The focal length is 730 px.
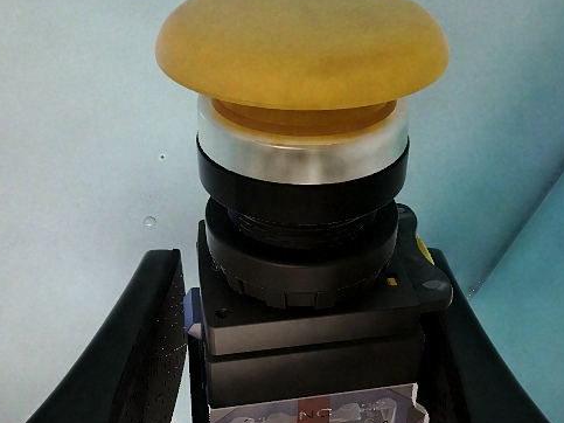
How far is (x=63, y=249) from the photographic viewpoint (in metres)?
0.192

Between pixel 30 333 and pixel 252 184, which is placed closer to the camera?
pixel 252 184

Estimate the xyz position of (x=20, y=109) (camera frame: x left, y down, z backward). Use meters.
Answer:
(0.061, -0.024, -0.174)

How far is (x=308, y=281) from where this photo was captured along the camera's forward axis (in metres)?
0.098

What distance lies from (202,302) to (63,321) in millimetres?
108

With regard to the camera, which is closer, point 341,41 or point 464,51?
point 341,41

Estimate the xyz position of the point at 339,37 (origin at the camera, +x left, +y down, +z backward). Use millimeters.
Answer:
(-7, -20, -83)

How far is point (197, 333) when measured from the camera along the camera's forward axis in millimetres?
113

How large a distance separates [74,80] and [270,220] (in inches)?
3.89

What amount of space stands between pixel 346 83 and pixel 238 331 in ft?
0.132

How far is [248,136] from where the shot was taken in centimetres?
8.9

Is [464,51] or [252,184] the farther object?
[464,51]

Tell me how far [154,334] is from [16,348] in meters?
0.099

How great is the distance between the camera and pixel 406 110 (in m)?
0.096

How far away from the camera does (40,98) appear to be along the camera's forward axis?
17.4cm

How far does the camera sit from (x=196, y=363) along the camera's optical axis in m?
0.126

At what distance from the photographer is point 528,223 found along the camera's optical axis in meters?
0.225
